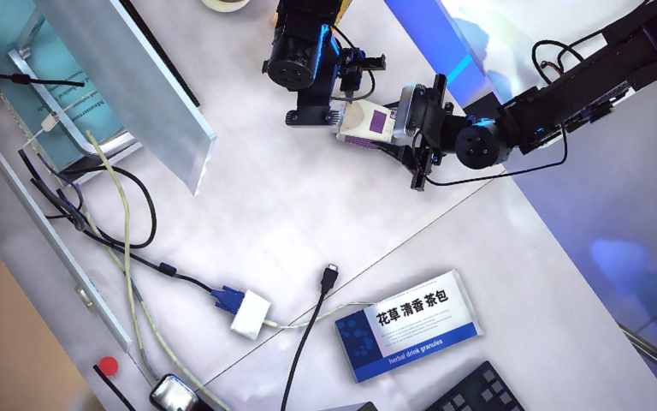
How far is the point at (x=622, y=260) to the blue vga plug at (x=229, y=301)?
A: 48cm
B: 187cm
C: 119cm
D: 76cm
C: 119cm
How far is the monitor at (x=124, y=68) to the point at (x=256, y=214)?
A: 23cm
B: 47cm
B: 47cm
How far is the point at (x=136, y=155) to the point at (x=586, y=63)?
A: 42cm
B: 94cm
C: 63cm
D: 141cm
C: 63cm
How far is the point at (x=583, y=160) to the point at (x=228, y=10)?
A: 55cm
B: 112cm
B: 112cm
I wonder if the blue vga plug at (x=229, y=301) is further away from the camera than the monitor at (x=124, y=68).
A: No
B: Yes
B: Yes
How far is the point at (x=256, y=214) from me, looking through this camera?
A: 180cm
B: 305cm
C: 106cm
D: 516cm
A: 180cm
How far is the point at (x=586, y=63) from me, looking through this camera?
A: 109cm
B: 75cm
C: 157cm
C: 157cm
